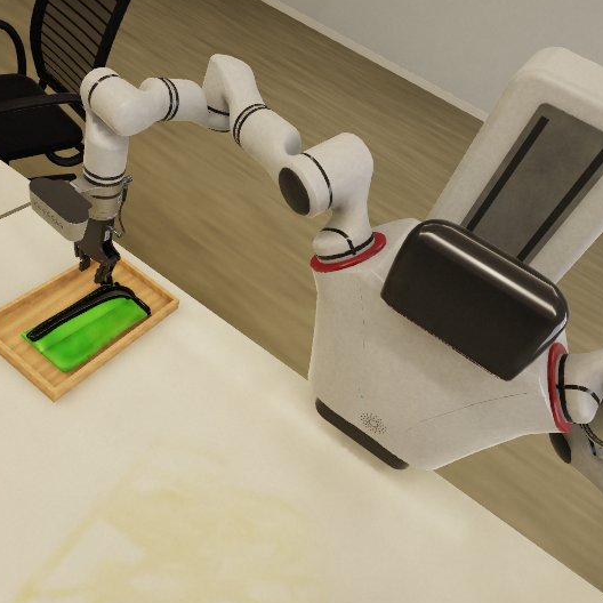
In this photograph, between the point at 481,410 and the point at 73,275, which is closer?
the point at 481,410

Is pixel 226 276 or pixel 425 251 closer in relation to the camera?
pixel 425 251

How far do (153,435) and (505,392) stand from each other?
52.9 cm

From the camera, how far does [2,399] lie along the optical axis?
2.720 feet

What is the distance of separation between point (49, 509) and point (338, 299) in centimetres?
48.6

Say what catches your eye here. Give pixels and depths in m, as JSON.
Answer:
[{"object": "wooden tray wall", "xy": [11, 356], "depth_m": 0.852}, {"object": "green cloth", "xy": [110, 314], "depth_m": 0.974}]

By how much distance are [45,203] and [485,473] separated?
188.7cm

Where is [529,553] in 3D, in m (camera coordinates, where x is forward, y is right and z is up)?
(0.950, 0.375, -0.413)

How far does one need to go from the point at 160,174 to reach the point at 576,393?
239.8 cm

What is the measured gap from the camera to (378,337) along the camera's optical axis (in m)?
0.70

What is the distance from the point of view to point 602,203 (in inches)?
25.97

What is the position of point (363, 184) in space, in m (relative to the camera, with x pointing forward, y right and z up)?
(0.702, 0.080, 0.152)

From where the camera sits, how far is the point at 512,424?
68.8 cm

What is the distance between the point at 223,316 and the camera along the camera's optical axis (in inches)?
86.28

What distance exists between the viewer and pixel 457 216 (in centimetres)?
75.7

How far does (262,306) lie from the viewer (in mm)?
2297

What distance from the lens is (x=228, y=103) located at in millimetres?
783

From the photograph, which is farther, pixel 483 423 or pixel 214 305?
pixel 214 305
